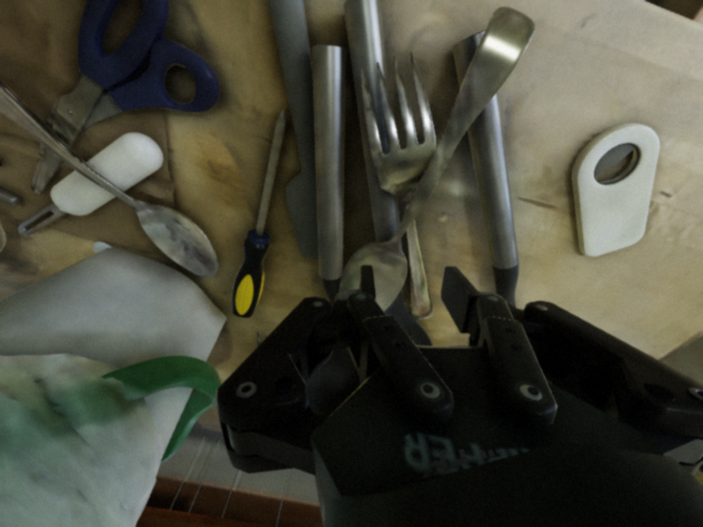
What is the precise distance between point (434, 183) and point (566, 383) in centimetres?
12.4

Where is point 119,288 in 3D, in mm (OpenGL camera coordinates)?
(-196, -21, -236)

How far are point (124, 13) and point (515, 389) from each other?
0.279 metres

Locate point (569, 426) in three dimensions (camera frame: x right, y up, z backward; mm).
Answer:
(55, -41, -70)

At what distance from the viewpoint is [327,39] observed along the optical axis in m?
0.174

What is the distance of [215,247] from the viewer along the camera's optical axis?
0.878 ft

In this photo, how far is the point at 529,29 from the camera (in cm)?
13.7

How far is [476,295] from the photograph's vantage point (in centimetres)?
13.1

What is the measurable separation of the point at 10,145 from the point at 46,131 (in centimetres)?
7.3

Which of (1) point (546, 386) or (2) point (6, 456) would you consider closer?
(1) point (546, 386)

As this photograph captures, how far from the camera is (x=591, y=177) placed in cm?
20.0

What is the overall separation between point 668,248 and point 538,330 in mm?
229

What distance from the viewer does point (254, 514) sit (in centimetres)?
43.5

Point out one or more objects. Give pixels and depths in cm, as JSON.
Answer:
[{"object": "blue scissors", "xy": [129, 62], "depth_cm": 17.9}, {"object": "metal utensil", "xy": [499, 56], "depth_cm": 14.1}, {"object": "large spoon", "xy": [484, 144], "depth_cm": 17.9}, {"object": "kitchen utensil", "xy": [332, 228], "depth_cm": 21.0}]

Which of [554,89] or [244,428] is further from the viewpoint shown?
[554,89]

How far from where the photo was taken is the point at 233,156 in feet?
0.717

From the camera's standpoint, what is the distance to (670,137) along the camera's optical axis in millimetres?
191

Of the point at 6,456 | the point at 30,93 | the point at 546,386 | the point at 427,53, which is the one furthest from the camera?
the point at 30,93
